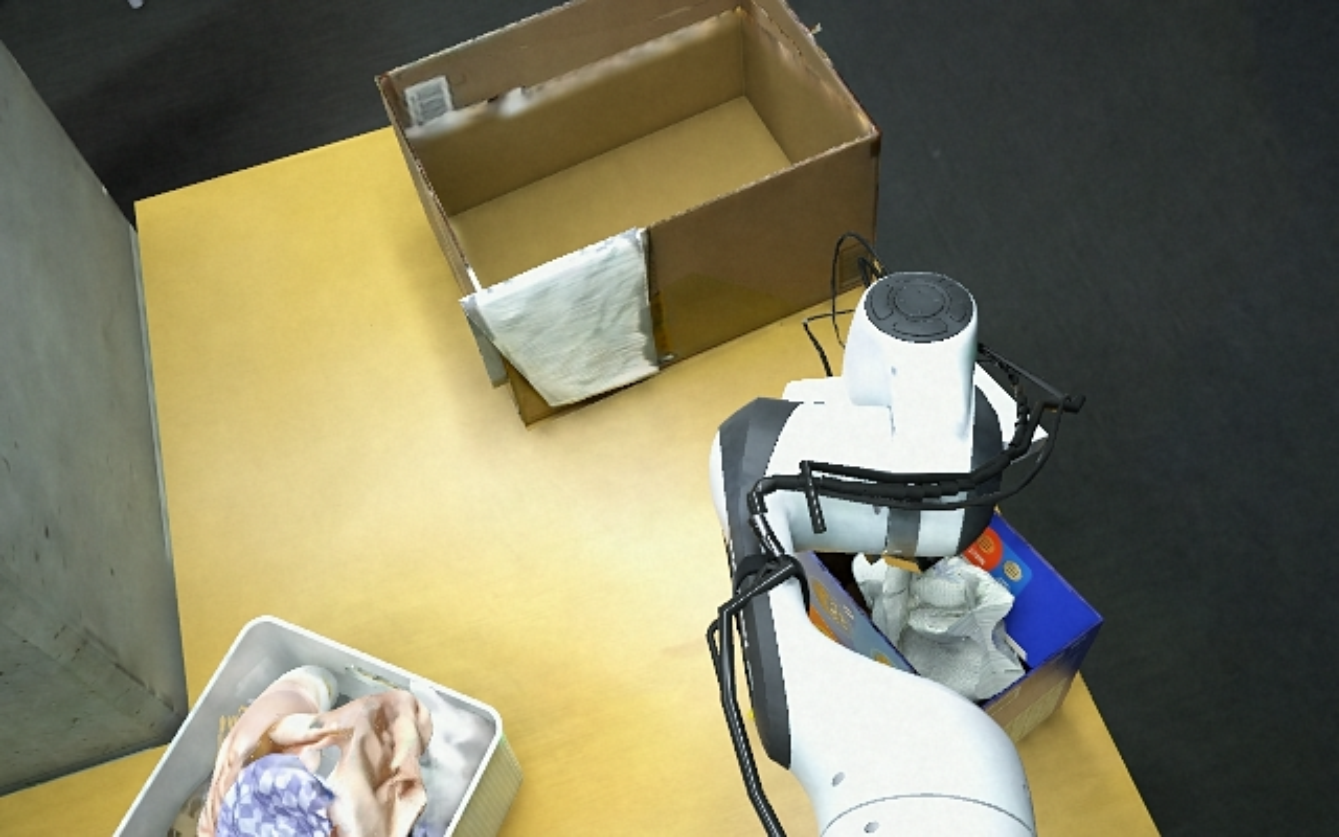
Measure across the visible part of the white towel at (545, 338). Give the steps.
Actual size ≈ 19.3 cm
Edges: (483, 362), (648, 299)
Apparent size = √((648 − 483)² + (362 − 299)²) = 177 px
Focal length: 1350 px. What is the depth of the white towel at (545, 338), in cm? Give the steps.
Distance = focal length × actual size ÷ apparent size = 1350 × 19.3 ÷ 177 = 147.2 cm
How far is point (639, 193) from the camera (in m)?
1.762
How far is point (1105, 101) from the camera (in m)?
2.722
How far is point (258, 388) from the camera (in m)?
1.672
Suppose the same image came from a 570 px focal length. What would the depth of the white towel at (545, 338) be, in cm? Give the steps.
Distance = focal length × actual size ÷ apparent size = 570 × 19.3 ÷ 177 = 62.2 cm
